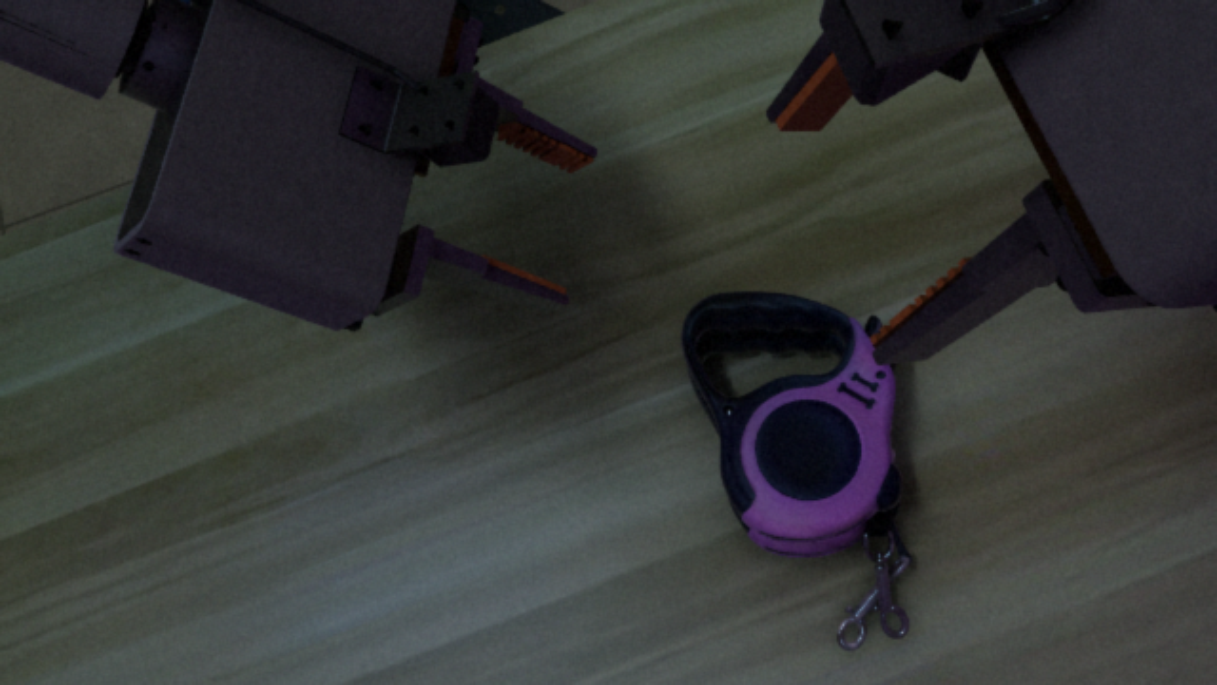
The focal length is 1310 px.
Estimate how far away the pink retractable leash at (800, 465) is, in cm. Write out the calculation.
True span ≈ 7.9 cm
Endpoints: (721, 469), (893, 461)
Apparent span = √((893 − 721)² + (469 − 461)²) = 172 px
Distance = focal length × true span / apparent span = 1310 × 7.9 / 172 = 60.2 cm
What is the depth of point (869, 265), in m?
0.697
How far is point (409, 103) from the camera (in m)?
0.463
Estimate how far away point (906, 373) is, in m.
0.673
